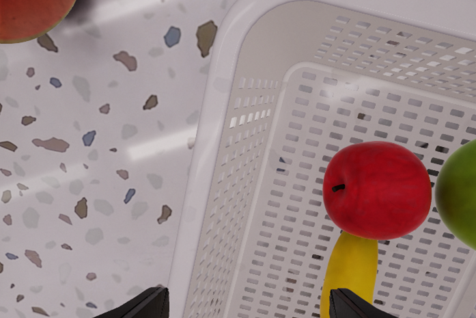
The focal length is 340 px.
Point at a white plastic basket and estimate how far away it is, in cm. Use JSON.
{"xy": [272, 53], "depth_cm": 19.5}
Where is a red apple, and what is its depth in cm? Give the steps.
Pixel: (358, 201)
Edge pixels: (322, 190), (431, 190)
Size in the image = 431 - 322 = 109 px
Actual size ≈ 6.8 cm
Depth = focal length · actual size / size in the image = 340 · 6.8 / 109 = 21.2 cm
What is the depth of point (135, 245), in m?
0.305
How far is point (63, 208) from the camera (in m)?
0.299
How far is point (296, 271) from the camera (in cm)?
30.3
